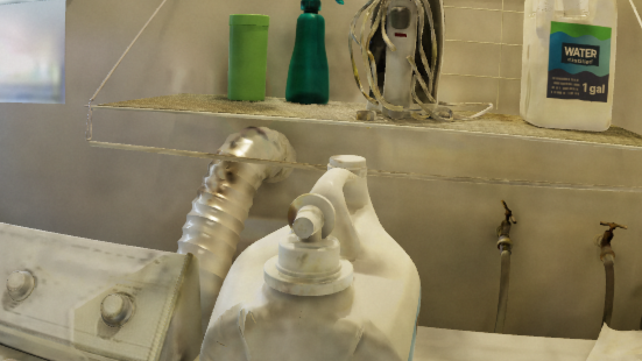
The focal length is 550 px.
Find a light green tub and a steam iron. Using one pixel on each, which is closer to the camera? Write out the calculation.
Light green tub: pixel (251, 33), depth ≈ 85.4 cm
Steam iron: pixel (394, 82), depth ≈ 69.5 cm
Comparison: 69.5 < 85.4
Closer: steam iron
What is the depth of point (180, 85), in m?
1.018
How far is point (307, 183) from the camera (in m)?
1.008
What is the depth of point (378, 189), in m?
0.985
